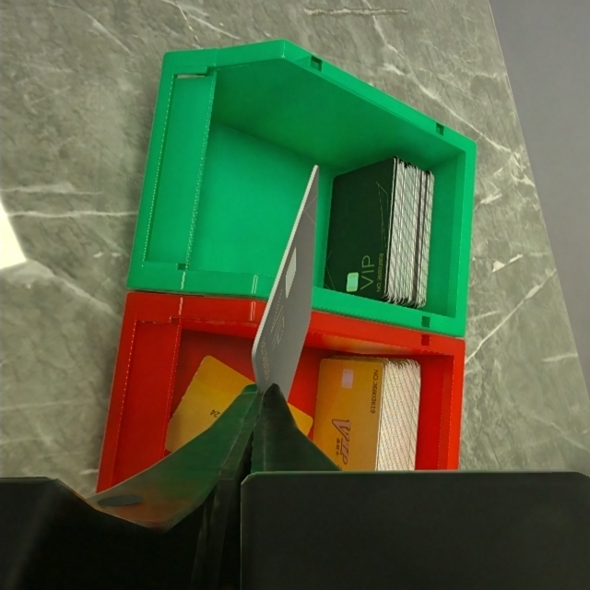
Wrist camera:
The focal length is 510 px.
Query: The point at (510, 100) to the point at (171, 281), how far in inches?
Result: 15.6 in
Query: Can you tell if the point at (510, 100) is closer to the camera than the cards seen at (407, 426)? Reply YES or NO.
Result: NO
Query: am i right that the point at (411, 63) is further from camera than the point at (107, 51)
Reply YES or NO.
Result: YES
